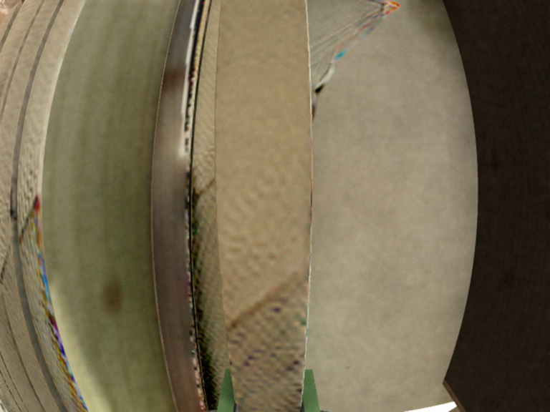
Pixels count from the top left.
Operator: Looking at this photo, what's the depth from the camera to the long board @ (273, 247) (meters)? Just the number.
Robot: 0.076
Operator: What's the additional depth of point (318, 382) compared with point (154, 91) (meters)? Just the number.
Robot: 0.179
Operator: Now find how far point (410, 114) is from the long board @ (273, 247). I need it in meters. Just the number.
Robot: 0.329
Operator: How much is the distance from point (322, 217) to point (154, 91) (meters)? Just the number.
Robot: 0.246
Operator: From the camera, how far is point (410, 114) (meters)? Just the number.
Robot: 0.306
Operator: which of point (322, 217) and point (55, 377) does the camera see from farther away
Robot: point (322, 217)
